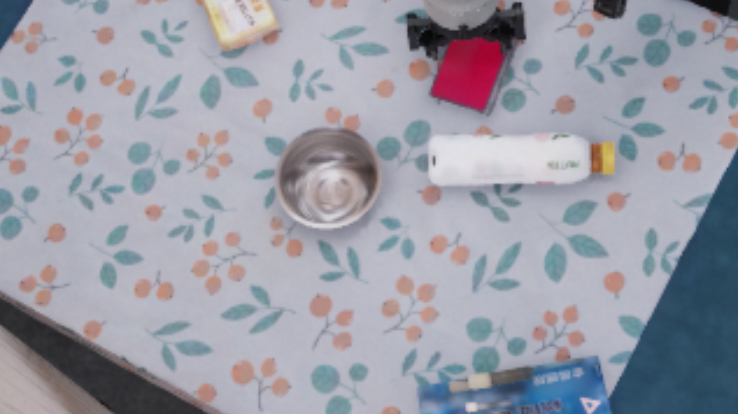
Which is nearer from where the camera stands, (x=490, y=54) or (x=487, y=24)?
(x=487, y=24)

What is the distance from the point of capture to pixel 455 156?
2.023m

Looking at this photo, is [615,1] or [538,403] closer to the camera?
[615,1]

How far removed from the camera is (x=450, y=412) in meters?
1.986

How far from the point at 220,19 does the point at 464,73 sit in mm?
320

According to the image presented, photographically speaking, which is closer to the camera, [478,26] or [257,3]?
[478,26]

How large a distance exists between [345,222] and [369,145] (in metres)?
0.100

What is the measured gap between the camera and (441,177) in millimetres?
2034

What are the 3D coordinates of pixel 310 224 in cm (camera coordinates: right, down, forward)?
(-7.0, 2.1, 202.4)

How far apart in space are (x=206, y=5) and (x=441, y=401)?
0.593m

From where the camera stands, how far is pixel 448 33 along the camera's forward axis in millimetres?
1969

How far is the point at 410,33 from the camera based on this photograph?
6.596 ft

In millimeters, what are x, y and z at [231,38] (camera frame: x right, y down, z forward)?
(-174, -215, 2143)

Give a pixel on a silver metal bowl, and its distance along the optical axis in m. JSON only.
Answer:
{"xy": [322, 194], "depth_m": 2.088}

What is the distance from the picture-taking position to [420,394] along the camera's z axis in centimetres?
199.6

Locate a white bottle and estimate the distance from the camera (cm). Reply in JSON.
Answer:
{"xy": [457, 152], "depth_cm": 202.3}

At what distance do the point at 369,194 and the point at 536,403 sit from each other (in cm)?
32.2

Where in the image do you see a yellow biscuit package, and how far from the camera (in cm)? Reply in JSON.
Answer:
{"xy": [250, 15], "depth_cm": 214.8}

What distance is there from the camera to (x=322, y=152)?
6.863 ft

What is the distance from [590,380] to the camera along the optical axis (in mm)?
1982

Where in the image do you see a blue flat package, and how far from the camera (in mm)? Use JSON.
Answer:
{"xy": [538, 401], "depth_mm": 1980}
